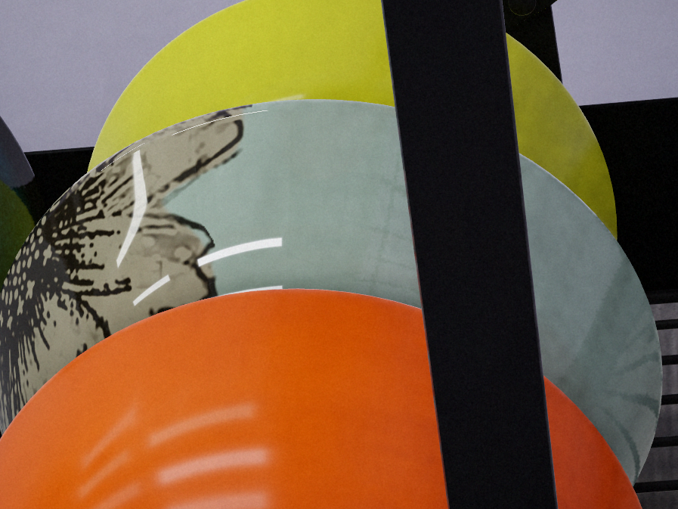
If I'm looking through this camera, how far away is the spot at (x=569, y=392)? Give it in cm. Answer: 39.7 centimeters
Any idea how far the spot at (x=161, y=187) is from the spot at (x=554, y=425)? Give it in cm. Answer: 8.3 centimeters
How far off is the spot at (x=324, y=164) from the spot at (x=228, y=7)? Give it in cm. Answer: 10.2 centimeters
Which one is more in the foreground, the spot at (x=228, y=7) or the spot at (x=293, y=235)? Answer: the spot at (x=293, y=235)
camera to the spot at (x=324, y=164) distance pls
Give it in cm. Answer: 39.5 centimeters
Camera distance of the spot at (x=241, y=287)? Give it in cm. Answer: 38.5 centimeters
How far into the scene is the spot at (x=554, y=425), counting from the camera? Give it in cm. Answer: 35.8 centimeters
